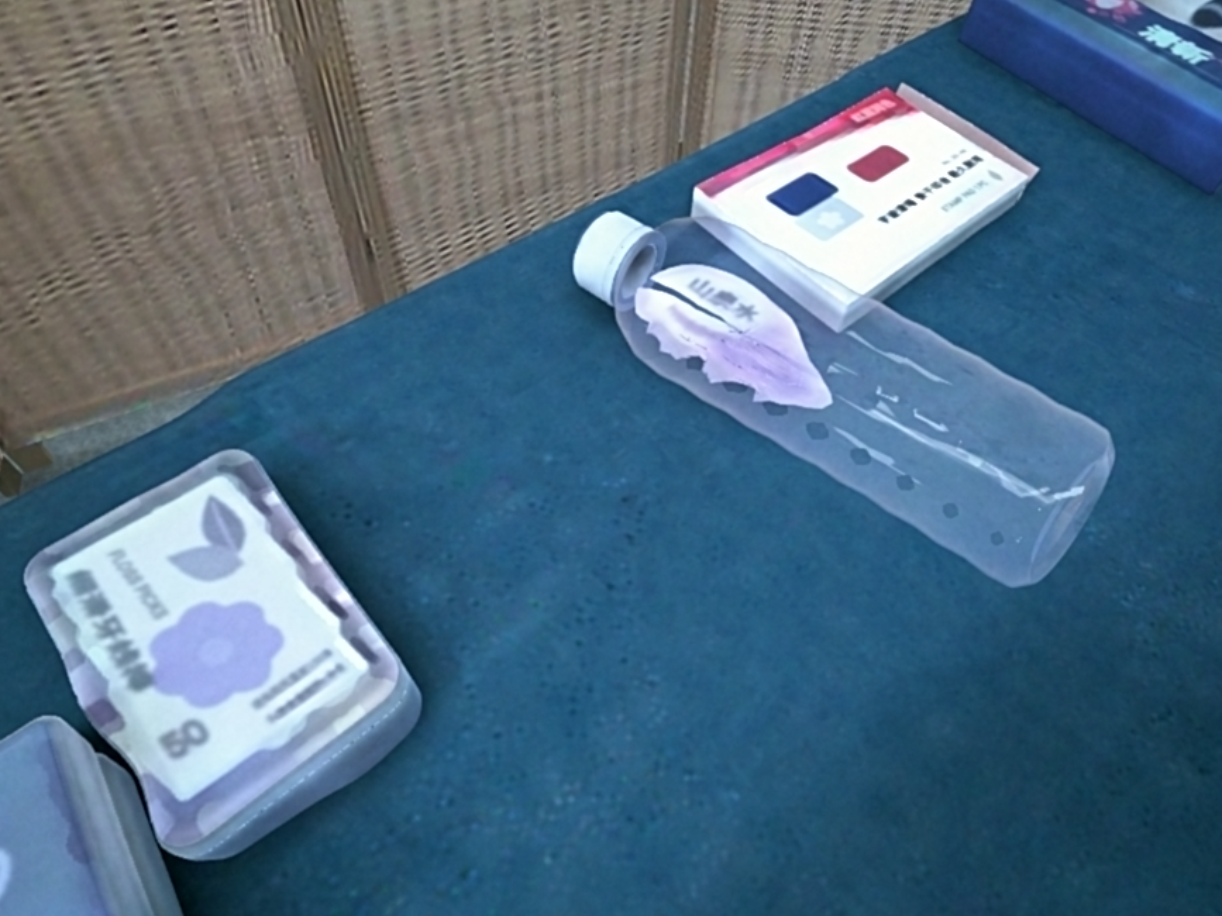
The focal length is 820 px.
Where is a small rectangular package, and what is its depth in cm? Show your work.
Location: (254, 617)
Endpoints: (134, 499), (311, 805)
Size in the image = √((311 − 134)² + (805 − 499)²) = 354 px
Real size ≈ 9.1 cm
Distance = focal length × real size ÷ size in the image = 820 × 9.1 ÷ 354 = 21.1 cm
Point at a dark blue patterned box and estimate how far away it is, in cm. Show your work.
Location: (1180, 104)
Endpoints: (1090, 123), (1157, 12)
Size in the image = √((1157 − 1090)² + (123 − 12)²) = 130 px
Real size ≈ 6.4 cm
Distance = focal length × real size ÷ size in the image = 820 × 6.4 ÷ 130 = 40.4 cm
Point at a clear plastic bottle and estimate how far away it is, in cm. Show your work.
Location: (991, 465)
Endpoints: (620, 263), (1084, 522)
Size in the image = √((1084 − 620)² + (522 − 263)²) = 531 px
Real size ≈ 15.7 cm
Distance = focal length × real size ÷ size in the image = 820 × 15.7 ÷ 531 = 24.2 cm
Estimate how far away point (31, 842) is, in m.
0.155
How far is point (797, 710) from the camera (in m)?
0.230
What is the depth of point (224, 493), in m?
0.218
